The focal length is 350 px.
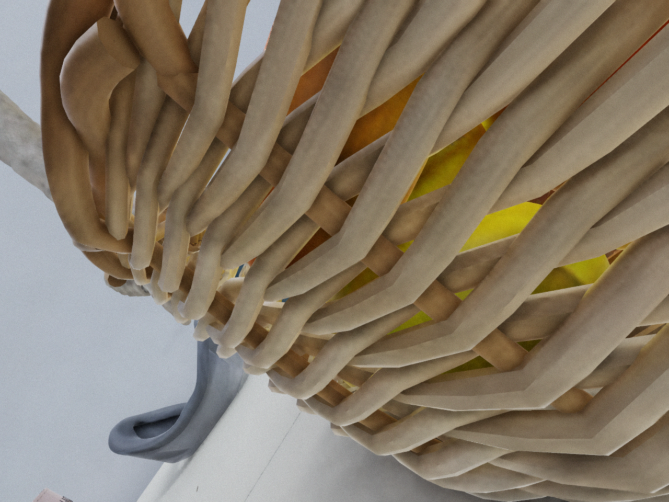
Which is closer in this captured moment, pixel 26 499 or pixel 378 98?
pixel 378 98

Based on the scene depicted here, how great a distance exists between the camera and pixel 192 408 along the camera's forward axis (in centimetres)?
36.8

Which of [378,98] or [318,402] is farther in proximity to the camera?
[318,402]

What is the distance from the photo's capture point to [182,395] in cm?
54.2

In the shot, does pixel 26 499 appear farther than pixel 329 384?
Yes

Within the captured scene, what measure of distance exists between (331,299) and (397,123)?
6.6 centimetres

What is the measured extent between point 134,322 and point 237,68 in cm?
45.3

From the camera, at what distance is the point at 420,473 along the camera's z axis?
64 mm

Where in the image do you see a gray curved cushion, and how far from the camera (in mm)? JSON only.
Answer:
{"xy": [146, 432], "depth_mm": 425}

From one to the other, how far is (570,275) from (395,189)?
36 mm

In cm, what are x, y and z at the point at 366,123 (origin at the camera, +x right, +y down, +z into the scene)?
(0.6, -2.3, 6.3)

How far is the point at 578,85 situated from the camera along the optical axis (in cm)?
2.6

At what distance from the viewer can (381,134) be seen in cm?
6.4

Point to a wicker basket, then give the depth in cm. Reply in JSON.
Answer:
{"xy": [574, 433], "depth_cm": 3.9}

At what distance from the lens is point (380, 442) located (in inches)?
2.39

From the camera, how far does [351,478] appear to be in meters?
0.123

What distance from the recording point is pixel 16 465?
1.574 feet

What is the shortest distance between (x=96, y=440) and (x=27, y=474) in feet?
0.290

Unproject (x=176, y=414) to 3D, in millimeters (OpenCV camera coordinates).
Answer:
(-199, 205, 441)
